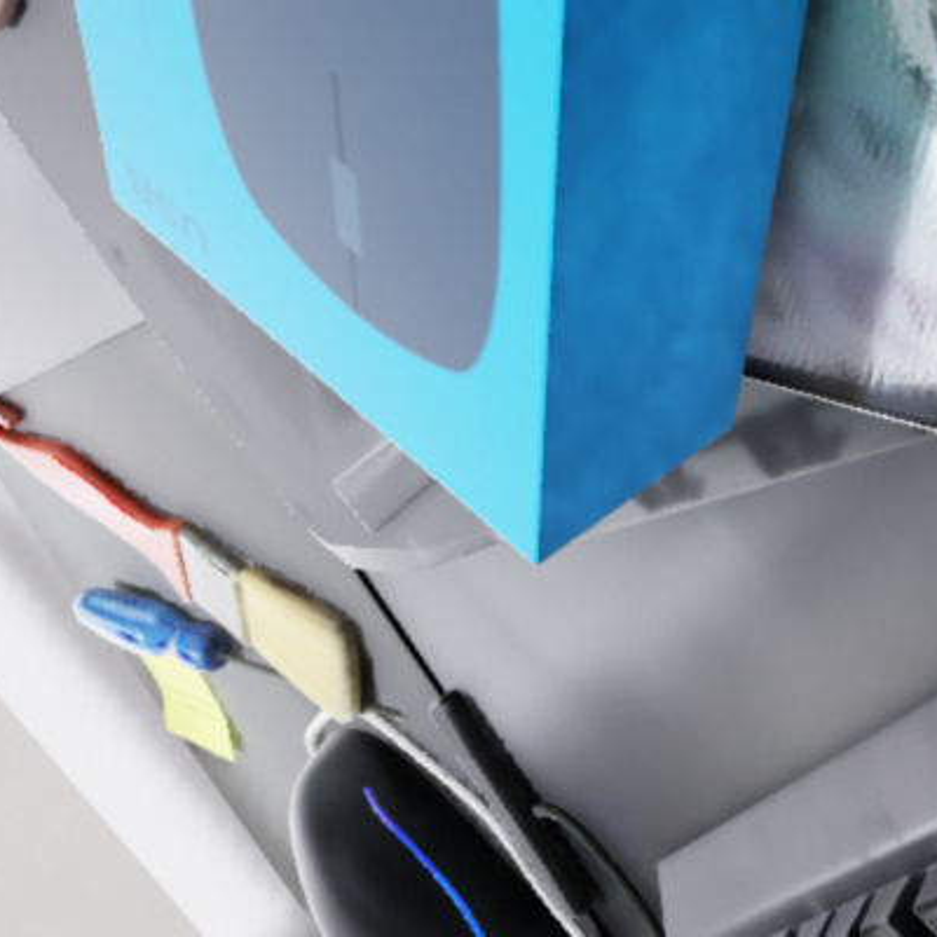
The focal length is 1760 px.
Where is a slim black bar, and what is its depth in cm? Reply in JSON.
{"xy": [572, 898], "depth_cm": 51.1}
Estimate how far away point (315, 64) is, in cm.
20.6
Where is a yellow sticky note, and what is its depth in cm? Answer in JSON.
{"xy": [174, 680], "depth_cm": 68.0}
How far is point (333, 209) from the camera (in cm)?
22.4
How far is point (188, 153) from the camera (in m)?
0.25
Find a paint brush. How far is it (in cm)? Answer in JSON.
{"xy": [284, 635], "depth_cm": 54.4}
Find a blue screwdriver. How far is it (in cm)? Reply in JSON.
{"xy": [155, 638], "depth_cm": 61.9}
